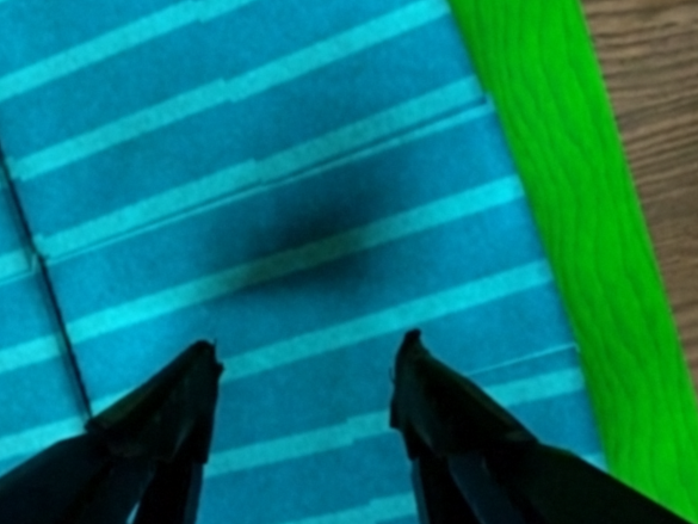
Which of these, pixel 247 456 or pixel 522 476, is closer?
pixel 522 476

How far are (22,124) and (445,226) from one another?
0.134 metres

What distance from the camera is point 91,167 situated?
122 millimetres

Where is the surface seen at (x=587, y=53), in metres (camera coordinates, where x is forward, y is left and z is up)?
(0.135, -0.068, 0.063)

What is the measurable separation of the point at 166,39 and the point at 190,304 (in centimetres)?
8.1

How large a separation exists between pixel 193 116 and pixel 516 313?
0.367ft

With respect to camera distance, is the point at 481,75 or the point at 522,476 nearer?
the point at 522,476

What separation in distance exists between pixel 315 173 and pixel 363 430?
0.259ft

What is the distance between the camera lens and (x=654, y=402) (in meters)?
0.156

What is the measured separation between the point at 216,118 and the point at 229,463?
0.349ft

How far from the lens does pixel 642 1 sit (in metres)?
0.205

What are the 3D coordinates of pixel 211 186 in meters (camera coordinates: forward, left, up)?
(0.126, 0.043, 0.023)

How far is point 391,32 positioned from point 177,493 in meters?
0.123

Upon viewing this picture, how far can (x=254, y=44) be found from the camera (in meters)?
0.120

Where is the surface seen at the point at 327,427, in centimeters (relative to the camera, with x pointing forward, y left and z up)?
(14.3, 0.9, -4.9)

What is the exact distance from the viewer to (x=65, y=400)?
0.424 feet

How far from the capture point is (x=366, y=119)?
127mm

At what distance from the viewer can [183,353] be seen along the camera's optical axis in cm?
8.5

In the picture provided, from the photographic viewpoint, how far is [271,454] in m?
0.143

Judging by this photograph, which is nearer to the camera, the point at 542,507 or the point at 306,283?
the point at 542,507

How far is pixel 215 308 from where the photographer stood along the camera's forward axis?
0.133 meters
